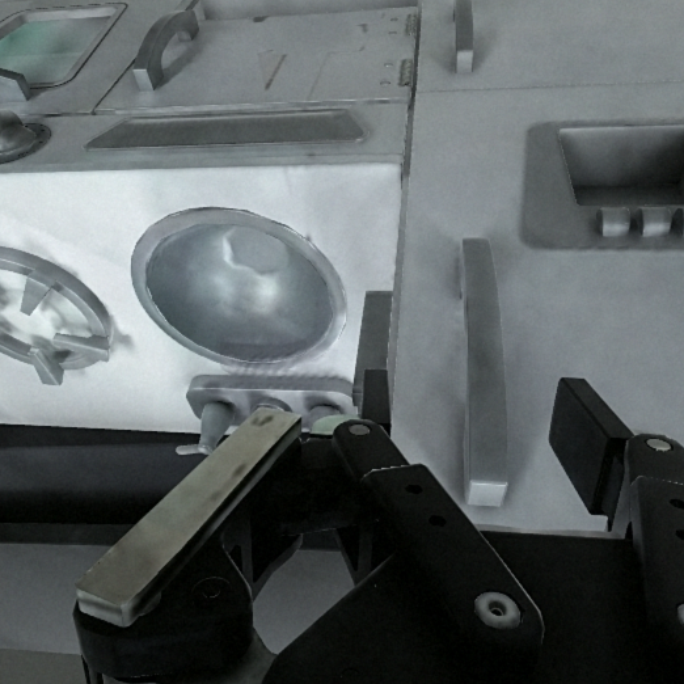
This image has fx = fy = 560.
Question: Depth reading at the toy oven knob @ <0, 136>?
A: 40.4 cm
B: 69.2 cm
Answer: A: 40.4 cm

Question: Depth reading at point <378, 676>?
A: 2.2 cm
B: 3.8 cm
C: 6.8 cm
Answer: C: 6.8 cm

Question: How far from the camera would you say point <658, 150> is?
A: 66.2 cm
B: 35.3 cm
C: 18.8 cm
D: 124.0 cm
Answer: B: 35.3 cm

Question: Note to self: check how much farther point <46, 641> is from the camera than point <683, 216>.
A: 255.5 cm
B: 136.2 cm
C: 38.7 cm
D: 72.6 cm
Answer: D: 72.6 cm

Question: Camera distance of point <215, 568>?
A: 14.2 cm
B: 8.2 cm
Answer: B: 8.2 cm

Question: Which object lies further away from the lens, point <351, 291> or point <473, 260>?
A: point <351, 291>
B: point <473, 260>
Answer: A: point <351, 291>

